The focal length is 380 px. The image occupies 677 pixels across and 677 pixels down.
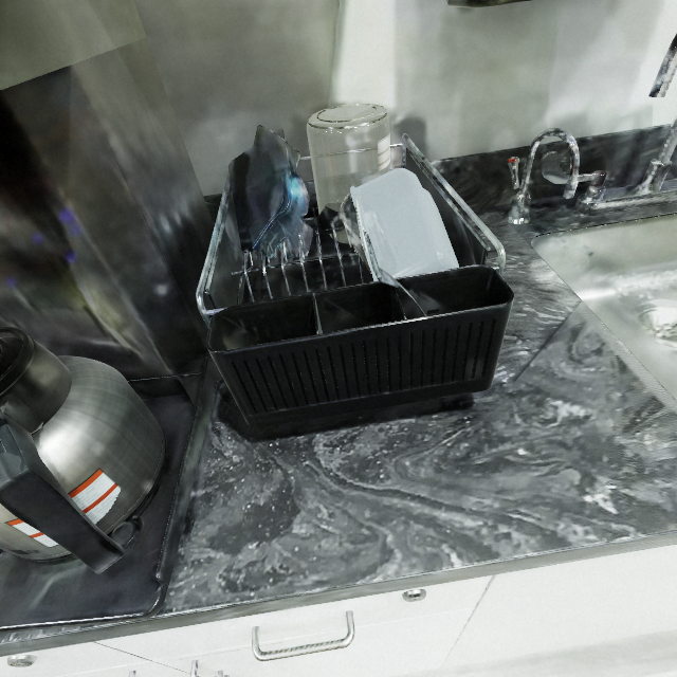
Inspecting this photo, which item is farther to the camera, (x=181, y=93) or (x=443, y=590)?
(x=181, y=93)

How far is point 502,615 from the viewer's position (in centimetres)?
50.8

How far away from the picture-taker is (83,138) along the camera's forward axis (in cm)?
29.4

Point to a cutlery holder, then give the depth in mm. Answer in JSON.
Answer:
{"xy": [327, 358], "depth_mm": 324}

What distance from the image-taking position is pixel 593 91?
25.15 inches

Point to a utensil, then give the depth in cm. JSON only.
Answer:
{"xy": [383, 278], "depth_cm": 32.3}

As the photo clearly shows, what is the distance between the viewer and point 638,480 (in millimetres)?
348

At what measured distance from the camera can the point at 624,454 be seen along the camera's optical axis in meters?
0.367

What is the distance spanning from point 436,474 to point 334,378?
142 millimetres

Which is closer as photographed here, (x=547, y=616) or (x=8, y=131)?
(x=8, y=131)

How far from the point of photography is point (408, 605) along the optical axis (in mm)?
420

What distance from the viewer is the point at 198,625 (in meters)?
0.377

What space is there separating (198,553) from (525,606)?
417mm

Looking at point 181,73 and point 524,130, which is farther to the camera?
point 524,130

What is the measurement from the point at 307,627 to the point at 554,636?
1.819 ft

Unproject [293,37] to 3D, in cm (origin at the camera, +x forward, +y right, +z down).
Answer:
(54.7, -6.4, -42.9)

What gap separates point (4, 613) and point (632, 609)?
31.90 inches

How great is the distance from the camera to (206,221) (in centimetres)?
51.4

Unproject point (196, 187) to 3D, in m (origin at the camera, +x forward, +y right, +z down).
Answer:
(0.490, -0.182, -0.192)
